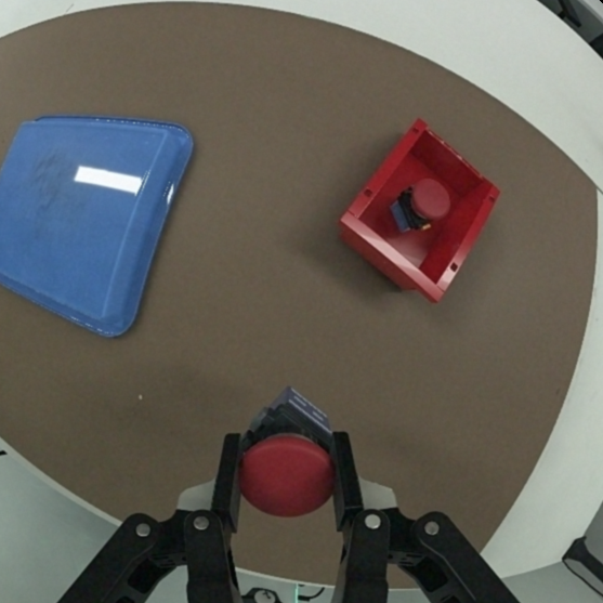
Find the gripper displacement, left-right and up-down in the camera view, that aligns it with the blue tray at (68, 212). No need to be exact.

25 cm to the left / 9 cm up.

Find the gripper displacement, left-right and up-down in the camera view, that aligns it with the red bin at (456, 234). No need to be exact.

17 cm to the right / 6 cm up.

